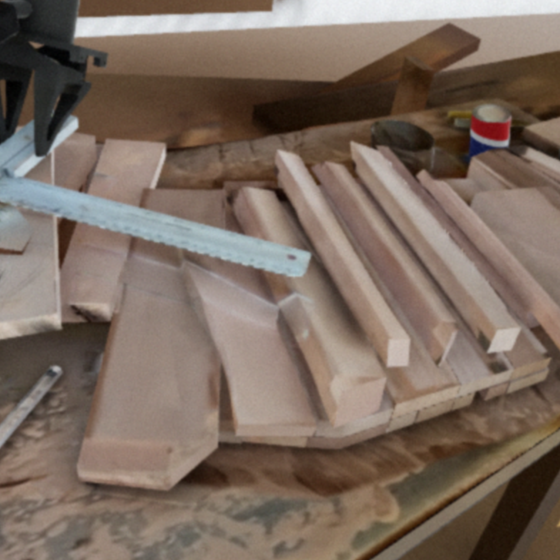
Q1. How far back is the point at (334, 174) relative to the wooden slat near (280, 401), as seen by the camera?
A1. About 9.1 in.

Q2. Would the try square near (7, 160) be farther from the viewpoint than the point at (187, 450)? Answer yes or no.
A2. Yes

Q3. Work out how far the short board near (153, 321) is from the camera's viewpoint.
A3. That's 22.3 in.

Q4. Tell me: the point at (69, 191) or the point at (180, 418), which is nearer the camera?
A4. The point at (180, 418) is closer.

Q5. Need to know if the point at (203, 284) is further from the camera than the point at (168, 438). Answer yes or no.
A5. Yes

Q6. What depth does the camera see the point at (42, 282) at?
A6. It's roughly 21.8 in from the lens.

